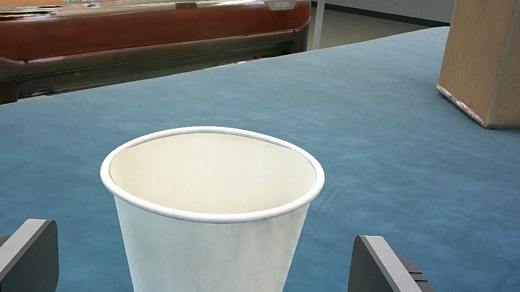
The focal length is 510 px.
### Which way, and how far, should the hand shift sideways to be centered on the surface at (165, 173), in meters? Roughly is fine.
0.02 meters to the left

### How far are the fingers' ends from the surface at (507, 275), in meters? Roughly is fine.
0.20 meters

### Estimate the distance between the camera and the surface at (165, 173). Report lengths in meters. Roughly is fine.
0.20 meters

